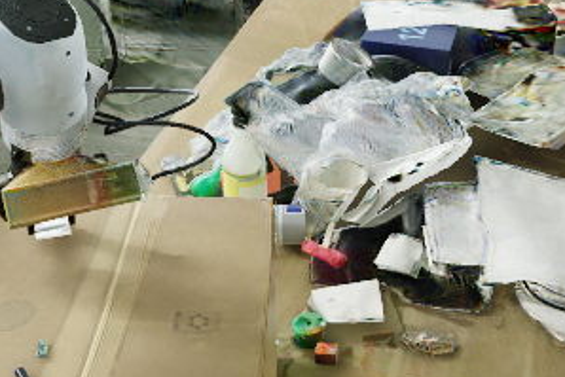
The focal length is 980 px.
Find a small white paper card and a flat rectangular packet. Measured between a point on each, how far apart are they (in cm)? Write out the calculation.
Small white paper card: pixel (327, 304), depth ≈ 138.8 cm
Flat rectangular packet: pixel (545, 103), depth ≈ 173.2 cm
Offset across the image ≈ 51.4 cm
Depth offset = 173.2 - 138.8 = 34.4 cm
Distance = sqrt(offset across the image^2 + depth offset^2) = sqrt(51.4^2 + 34.4^2) = 61.8 cm
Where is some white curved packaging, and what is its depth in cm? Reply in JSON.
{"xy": [382, 177], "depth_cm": 155.1}
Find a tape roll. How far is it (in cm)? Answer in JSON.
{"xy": [336, 71], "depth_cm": 172.2}
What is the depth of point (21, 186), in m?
0.954
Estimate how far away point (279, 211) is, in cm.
152.1
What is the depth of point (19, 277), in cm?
109.6
